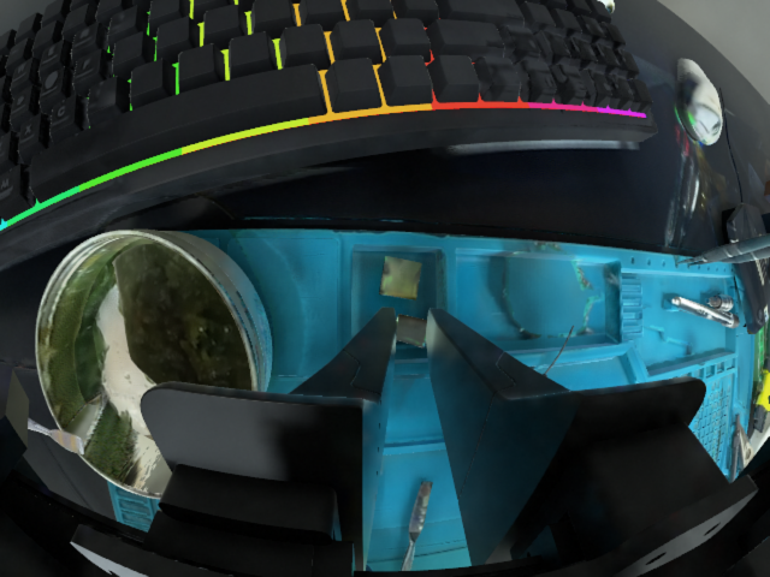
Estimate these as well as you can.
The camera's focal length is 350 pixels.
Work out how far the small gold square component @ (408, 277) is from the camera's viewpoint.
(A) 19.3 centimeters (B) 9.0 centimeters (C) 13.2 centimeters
C
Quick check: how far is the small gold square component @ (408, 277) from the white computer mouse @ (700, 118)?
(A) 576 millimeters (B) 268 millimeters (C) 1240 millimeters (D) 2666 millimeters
B
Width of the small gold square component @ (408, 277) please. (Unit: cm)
1.4 centimeters.
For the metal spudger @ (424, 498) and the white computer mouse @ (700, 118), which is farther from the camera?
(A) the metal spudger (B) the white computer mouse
B
